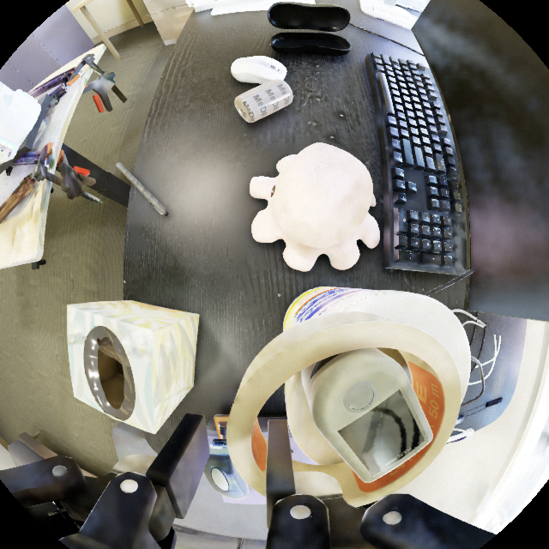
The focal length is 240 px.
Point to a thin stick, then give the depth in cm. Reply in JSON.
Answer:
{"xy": [151, 197], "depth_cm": 30.3}

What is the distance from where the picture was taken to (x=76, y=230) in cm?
104.6

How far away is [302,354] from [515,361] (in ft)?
1.971

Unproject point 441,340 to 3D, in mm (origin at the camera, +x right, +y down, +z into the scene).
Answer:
(85, 34, 96)

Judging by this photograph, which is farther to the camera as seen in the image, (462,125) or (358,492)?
(462,125)

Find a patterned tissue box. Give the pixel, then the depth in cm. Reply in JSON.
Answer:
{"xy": [128, 382], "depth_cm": 17.9}

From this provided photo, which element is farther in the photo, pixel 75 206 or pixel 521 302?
pixel 75 206

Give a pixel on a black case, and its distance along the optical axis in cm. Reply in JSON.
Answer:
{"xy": [331, 17], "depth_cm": 26.5}

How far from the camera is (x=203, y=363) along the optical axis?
0.304 meters

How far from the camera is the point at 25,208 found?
30.5 centimetres

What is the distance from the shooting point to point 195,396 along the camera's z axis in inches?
11.89

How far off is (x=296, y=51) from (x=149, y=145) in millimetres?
330

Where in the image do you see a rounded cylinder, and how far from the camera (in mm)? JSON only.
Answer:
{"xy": [251, 105], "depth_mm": 272}

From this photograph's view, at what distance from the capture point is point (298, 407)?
9.5cm

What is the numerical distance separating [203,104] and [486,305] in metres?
0.498

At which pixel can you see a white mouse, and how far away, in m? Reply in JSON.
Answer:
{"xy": [260, 68], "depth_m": 0.289}

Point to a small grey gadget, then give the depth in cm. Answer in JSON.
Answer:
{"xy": [365, 418], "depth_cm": 6.0}

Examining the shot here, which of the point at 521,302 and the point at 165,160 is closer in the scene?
the point at 521,302

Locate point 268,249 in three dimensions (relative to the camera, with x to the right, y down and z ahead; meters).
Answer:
(-0.008, -0.033, 0.309)

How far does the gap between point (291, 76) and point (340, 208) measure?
12.50 inches

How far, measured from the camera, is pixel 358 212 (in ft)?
0.719

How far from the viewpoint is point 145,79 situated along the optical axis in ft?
3.553

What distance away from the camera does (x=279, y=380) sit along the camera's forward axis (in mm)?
69
